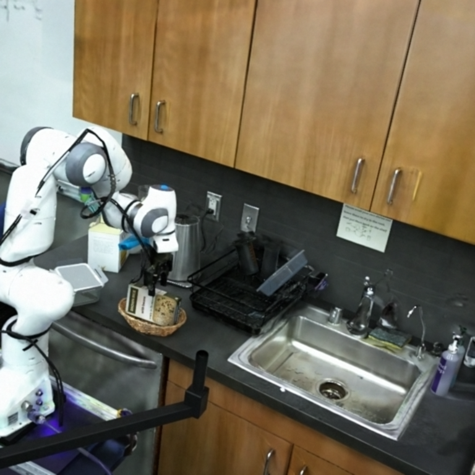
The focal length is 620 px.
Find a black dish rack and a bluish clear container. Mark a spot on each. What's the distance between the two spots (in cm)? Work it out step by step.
Black dish rack: at (319, 278), depth ≈ 219.0 cm
Bluish clear container: at (277, 276), depth ≈ 211.1 cm
Difference across the image ≈ 15.3 cm
Depth difference = 219.0 - 211.1 = 7.9 cm
Total distance = √(difference across the image² + depth difference²) = √(15.3² + 7.9²) = 17.2 cm
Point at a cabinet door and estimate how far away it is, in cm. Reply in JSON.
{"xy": [101, 75], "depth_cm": 213.6}
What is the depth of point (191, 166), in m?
2.433
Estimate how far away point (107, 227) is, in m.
2.278
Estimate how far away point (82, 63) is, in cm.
216.0
